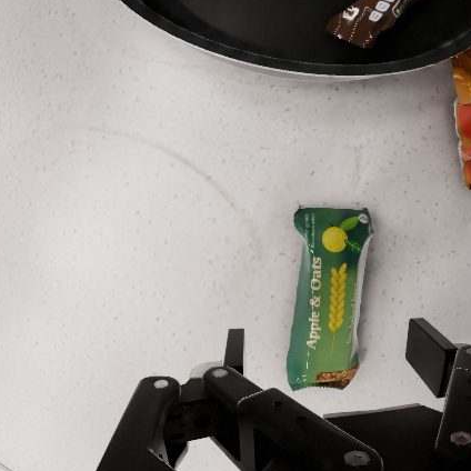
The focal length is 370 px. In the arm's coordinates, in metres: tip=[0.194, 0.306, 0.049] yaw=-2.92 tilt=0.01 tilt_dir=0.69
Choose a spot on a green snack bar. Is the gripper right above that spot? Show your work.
Green snack bar: pixel (333, 267)
Going straight down, the gripper lands at: (306, 293)
Offset right in the image ≈ 0.015 m
Offset up in the image ≈ 0.018 m
Image right, in the arm's axes = (cos(yaw), sin(yaw)) = (cos(-2.92), sin(-2.92)) = (-0.976, -0.220)
Image up, in the arm's axes = (-sin(yaw), cos(yaw)) = (0.220, -0.976)
Move = offset right · image right + offset up · image up = 0.015 · (-0.976, -0.220) + 0.018 · (0.220, -0.976) = (-0.011, -0.021) m
Goal = tip + move = (0.194, 0.306) + (-0.011, -0.021) = (0.183, 0.285) m
Distance to move = √((-0.011)² + (-0.021)²) = 0.024 m
Lined up (within 0.02 m)? 0.024 ≥ 0.02, so no
